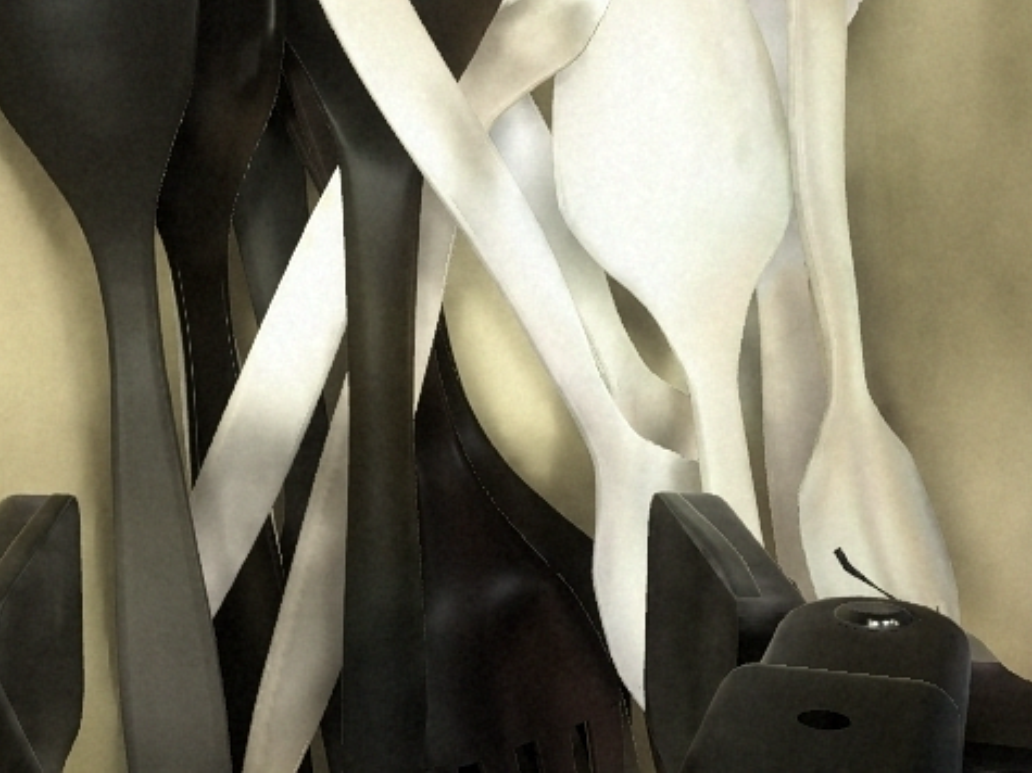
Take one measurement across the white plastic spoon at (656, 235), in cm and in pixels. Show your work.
Actual size ≈ 2.8 cm
Endpoints: (580, 242), (788, 225)
Size in the image = sqrt((788 - 580)^2 + (242 - 225)^2) = 209 px
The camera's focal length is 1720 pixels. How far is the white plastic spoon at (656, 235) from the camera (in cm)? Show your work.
Depth = focal length * actual size / size in the image = 1720 * 2.8 / 209 = 23.0 cm
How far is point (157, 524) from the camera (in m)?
0.22
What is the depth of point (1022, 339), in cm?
21.5
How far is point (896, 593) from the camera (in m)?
0.23
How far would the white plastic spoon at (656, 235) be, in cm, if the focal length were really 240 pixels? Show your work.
Depth = focal length * actual size / size in the image = 240 * 2.8 / 209 = 3.2 cm
